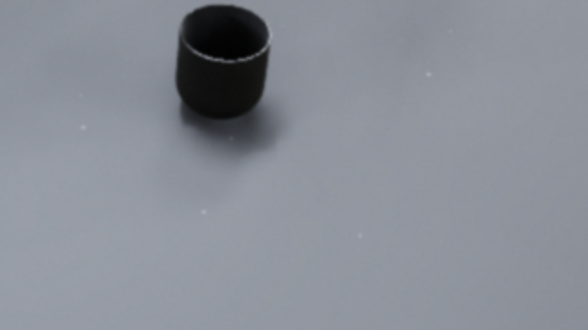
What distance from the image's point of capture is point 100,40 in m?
1.623

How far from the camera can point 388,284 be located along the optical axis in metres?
1.490

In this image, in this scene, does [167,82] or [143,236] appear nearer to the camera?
[143,236]

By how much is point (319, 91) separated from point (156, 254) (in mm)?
174

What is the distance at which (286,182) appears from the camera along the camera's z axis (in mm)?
1544

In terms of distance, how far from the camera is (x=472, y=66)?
64.53 inches

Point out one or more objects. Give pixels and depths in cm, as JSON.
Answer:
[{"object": "rounded cylinder", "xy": [211, 52], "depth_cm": 159.4}]

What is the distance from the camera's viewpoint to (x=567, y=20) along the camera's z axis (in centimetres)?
168.2

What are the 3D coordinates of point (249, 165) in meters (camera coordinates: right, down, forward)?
(-0.025, 0.000, 1.552)

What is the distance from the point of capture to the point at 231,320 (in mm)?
1457

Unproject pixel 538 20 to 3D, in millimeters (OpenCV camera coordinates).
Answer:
(149, -88, 1680)

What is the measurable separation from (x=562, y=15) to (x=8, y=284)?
1.374 ft

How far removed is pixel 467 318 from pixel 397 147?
14.1 cm

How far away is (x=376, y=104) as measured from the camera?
1604 mm

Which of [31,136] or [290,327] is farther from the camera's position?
[31,136]

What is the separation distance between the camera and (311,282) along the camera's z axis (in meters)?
1.485

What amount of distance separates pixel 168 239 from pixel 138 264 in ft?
0.088
